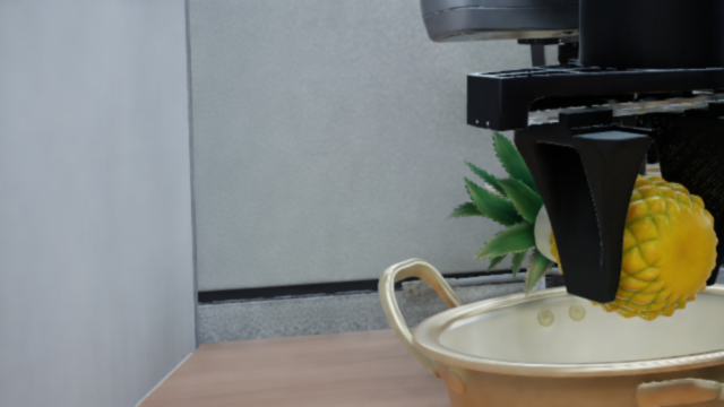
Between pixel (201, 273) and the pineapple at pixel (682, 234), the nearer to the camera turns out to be the pineapple at pixel (682, 234).
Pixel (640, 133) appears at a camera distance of 385mm.
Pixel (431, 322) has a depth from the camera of 479mm.
